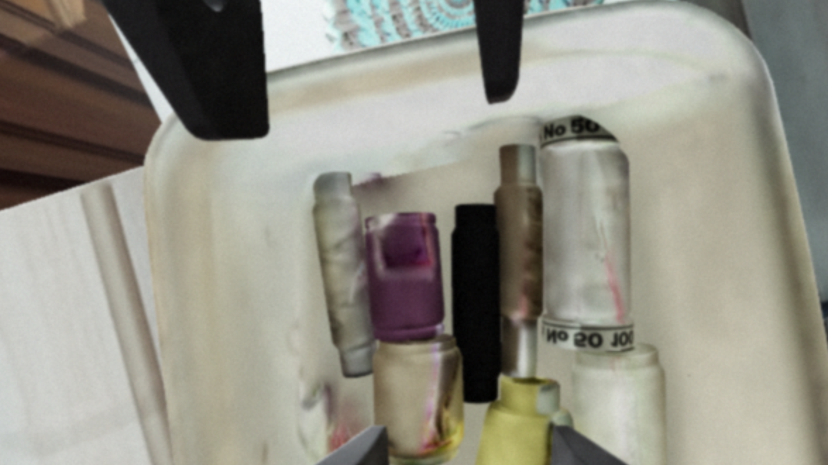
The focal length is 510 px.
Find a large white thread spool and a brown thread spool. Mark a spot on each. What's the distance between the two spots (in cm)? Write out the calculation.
Large white thread spool: pixel (603, 288), depth ≈ 10.6 cm
Brown thread spool: pixel (524, 195), depth ≈ 11.7 cm
Offset across the image ≈ 2.6 cm
Depth offset = 11.7 − 10.6 = 1.1 cm
Total distance = √(offset across the image² + depth offset²) = √(2.6² + 1.1²) = 2.8 cm
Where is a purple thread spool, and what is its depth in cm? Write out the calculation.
Location: (414, 290)
Edge pixels: (399, 213), (409, 340)
Size in the image = √((409 − 399)² + (340 − 213)²) = 127 px
True size ≈ 2.9 cm
Distance from the camera = focal length × true size ÷ size in the image = 510 × 2.9 ÷ 127 = 11.6 cm
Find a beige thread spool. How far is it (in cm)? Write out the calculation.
Location: (408, 402)
Edge pixels: (373, 402), (462, 400)
Size in the image = √((462 − 373)² + (402 − 400)²) = 89 px
True size ≈ 2.0 cm
Distance from the camera = focal length × true size ÷ size in the image = 510 × 2.0 ÷ 89 = 11.5 cm
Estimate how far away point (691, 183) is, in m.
0.09
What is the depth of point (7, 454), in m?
0.15
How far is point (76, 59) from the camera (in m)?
0.80
